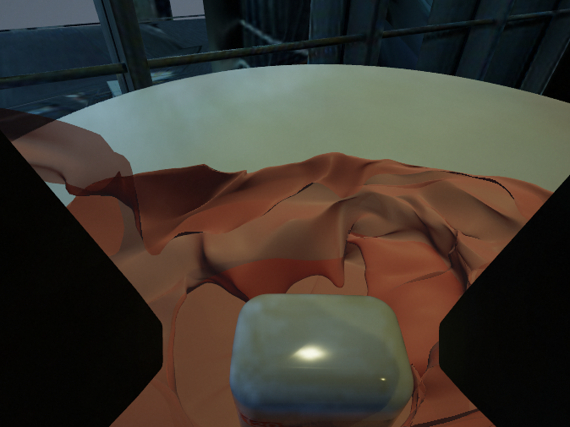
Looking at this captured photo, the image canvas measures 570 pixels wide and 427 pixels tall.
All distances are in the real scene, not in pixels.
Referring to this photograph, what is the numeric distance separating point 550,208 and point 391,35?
1.78m

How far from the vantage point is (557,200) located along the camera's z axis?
0.05 m

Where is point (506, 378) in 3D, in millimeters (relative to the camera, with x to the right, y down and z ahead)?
(41, 30, 59)

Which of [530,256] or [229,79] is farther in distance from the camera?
[229,79]

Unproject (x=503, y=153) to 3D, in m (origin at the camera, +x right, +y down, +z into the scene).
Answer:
(0.274, -0.075, 0.403)

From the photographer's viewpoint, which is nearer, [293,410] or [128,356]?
[128,356]

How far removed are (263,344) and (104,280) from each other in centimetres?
5.9

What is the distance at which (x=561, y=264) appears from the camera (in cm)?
4.7

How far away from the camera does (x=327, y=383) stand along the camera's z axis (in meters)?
0.10

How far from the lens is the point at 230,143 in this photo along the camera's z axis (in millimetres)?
417

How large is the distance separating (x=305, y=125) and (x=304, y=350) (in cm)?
39.2

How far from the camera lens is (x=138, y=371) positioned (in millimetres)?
75

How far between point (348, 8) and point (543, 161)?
1.42 metres

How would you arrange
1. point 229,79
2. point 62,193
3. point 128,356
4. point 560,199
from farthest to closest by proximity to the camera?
point 229,79 → point 62,193 → point 128,356 → point 560,199

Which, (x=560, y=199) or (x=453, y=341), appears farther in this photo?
(x=453, y=341)

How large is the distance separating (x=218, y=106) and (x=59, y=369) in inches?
19.56

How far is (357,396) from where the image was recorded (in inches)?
3.82

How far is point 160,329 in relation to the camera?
87 millimetres

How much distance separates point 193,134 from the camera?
0.43 metres

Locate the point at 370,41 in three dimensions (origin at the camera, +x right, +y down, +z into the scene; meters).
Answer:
(0.384, -0.769, 1.452)

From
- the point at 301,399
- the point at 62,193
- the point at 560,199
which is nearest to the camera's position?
the point at 560,199

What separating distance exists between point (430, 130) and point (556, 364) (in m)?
0.46

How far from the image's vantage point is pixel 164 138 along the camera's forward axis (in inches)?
16.78
